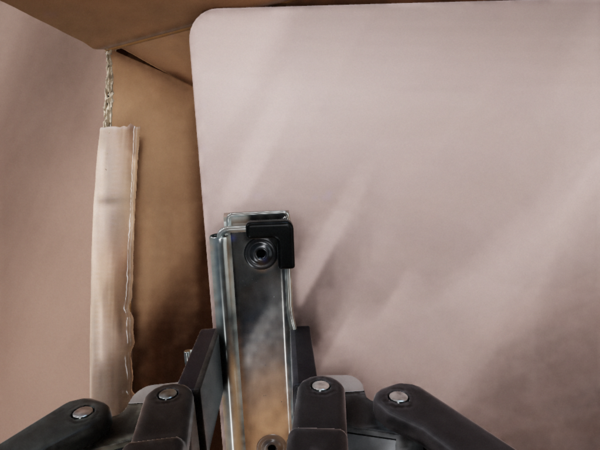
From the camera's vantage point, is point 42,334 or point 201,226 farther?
point 42,334

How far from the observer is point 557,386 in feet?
0.555

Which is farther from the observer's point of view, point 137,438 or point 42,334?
point 42,334

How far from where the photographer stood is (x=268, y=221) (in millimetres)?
147

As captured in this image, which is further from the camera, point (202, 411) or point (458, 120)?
point (458, 120)

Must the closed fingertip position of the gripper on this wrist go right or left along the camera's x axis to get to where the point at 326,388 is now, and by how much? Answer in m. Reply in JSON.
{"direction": "right", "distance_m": 0.021}

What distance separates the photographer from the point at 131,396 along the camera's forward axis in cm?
16.5

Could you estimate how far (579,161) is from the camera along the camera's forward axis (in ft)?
0.497

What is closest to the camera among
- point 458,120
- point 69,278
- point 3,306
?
point 458,120

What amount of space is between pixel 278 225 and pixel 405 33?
0.070m

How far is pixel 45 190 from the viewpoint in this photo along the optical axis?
1.509 ft

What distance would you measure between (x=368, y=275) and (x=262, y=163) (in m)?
0.051

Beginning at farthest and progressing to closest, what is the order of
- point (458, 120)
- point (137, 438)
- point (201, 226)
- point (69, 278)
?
point (69, 278) > point (201, 226) > point (458, 120) > point (137, 438)

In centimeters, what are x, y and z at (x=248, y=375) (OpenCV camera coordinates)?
(-1.8, 5.2, 16.2)

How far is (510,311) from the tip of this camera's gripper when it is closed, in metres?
0.089

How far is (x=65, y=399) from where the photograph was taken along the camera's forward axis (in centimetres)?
43.9

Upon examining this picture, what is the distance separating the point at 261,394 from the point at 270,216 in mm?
64

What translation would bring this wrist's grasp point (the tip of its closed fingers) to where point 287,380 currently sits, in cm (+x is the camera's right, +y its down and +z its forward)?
(1.0, 1.0, 0.2)

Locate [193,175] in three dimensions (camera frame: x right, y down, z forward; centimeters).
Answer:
(-4.7, -2.2, 20.7)

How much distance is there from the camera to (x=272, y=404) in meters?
0.165

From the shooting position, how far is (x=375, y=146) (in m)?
0.148

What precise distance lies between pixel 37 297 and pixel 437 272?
432 millimetres

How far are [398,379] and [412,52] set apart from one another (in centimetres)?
11.0

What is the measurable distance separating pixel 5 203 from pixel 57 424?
18.08 inches

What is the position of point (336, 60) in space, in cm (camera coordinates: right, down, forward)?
(1.1, -5.0, 14.1)

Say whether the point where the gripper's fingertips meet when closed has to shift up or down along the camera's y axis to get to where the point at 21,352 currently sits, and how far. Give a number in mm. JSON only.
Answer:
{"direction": "down", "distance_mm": 82}

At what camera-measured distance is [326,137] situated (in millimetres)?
146
